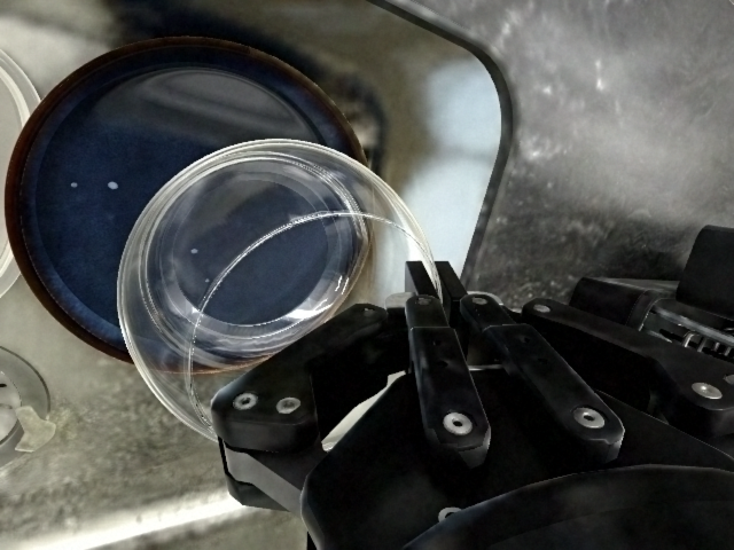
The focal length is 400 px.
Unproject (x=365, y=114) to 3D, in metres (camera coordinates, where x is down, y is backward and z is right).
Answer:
(-0.121, -0.299, -0.001)

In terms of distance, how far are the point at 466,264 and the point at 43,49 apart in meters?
0.257

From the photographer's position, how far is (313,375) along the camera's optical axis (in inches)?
3.90

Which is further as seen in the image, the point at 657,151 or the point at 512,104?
the point at 657,151

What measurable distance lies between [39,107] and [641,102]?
330 millimetres

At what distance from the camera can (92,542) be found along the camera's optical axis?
307 millimetres

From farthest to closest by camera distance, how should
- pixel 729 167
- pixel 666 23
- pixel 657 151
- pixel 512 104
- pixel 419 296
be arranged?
pixel 729 167 → pixel 657 151 → pixel 666 23 → pixel 512 104 → pixel 419 296

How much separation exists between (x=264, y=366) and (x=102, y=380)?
0.260 meters

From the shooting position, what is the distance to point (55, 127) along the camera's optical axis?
20.7 cm

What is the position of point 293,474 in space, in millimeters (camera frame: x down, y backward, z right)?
(40, -79, -15)

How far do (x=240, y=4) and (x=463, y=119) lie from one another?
0.136 metres

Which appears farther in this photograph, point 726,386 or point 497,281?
point 497,281

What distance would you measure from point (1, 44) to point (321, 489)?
274 mm

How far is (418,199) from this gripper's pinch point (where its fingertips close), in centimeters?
10.8

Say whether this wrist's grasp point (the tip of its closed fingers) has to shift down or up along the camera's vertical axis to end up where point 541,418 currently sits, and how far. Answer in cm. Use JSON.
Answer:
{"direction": "down", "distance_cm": 2.6}

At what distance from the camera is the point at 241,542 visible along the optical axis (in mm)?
342

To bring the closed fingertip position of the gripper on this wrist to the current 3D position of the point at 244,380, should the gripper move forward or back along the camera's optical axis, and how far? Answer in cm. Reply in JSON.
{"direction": "back", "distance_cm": 8.1}

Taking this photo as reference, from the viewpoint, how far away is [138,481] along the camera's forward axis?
12.78 inches

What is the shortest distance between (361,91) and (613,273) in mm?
228

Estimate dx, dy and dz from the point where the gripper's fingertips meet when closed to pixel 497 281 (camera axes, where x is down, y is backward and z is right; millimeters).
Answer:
(0, -57, 50)

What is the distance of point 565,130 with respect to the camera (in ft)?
0.708

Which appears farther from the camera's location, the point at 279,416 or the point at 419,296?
the point at 419,296

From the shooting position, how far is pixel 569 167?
0.228m

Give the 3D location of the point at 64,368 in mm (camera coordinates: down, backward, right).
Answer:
(65, -275, -209)

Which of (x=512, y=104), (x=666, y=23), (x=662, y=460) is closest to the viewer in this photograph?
(x=662, y=460)

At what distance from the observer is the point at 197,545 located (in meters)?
0.331

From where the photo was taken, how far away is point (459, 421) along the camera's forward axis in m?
0.075
